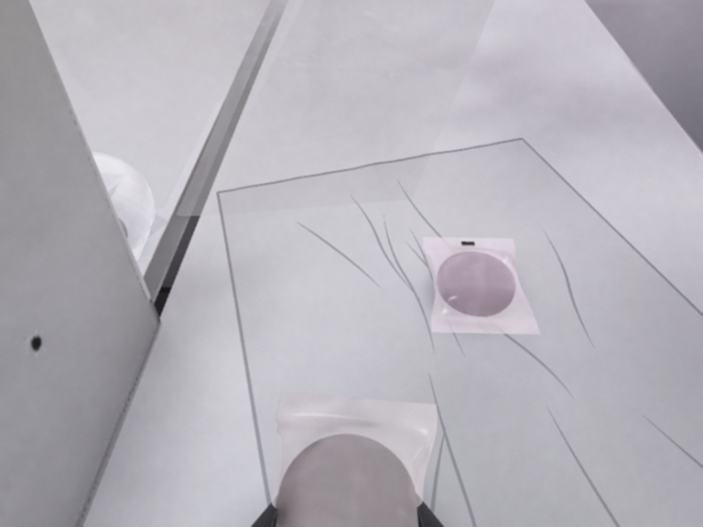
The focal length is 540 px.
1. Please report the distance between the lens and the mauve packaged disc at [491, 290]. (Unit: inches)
Roughly 11.9 inches
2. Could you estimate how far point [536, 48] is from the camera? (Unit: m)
Roughly 0.605 meters
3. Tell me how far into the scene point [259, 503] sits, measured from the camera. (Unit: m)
Roughly 0.240 meters
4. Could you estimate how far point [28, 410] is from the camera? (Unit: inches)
Roughly 7.7 inches
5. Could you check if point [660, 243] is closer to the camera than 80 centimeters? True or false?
True
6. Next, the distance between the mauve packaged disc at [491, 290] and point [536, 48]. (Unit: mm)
Roughly 419 millimeters
